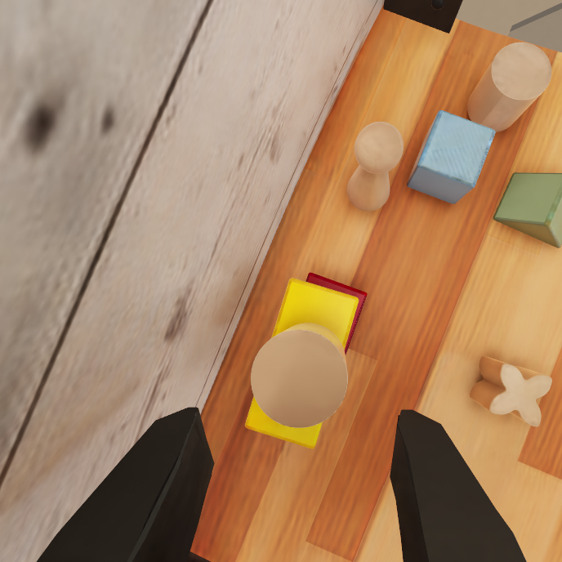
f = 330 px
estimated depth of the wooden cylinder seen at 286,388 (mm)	98
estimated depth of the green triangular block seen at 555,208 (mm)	149
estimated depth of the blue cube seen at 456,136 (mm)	151
